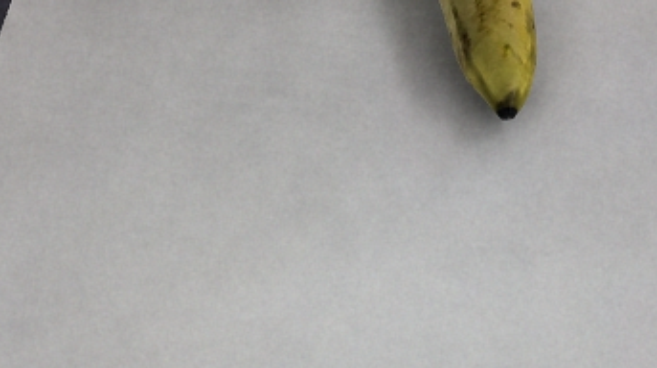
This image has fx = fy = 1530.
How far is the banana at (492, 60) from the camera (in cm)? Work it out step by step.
Real size ≈ 3.2 cm
Endpoints: (457, 60), (536, 60)
Size in the image = 536 - 457 = 79 px
Depth = focal length · real size / size in the image = 1530 · 3.2 / 79 = 62.0 cm
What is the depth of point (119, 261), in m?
0.604
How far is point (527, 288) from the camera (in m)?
0.595
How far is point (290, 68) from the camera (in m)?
0.647
